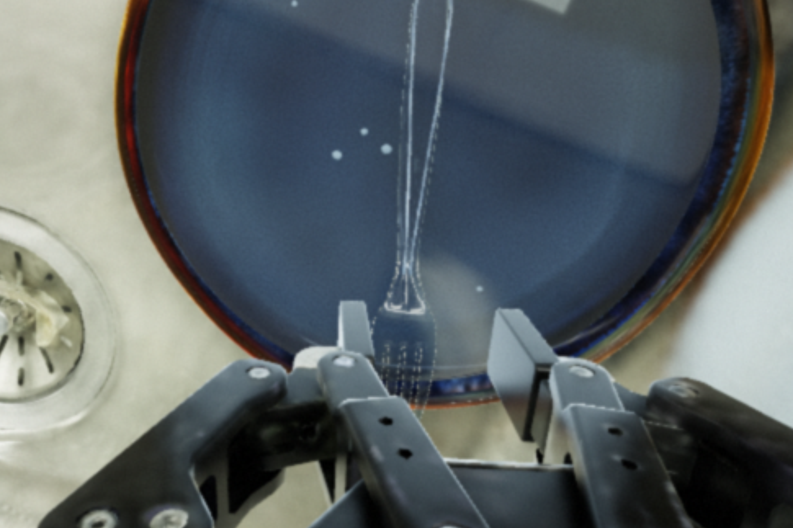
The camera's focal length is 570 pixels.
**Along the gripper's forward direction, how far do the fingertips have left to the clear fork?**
around 4.1 centimetres

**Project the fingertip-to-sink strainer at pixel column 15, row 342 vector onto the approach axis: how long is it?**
around 10.1 centimetres

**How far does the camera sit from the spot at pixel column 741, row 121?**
around 19.1 centimetres

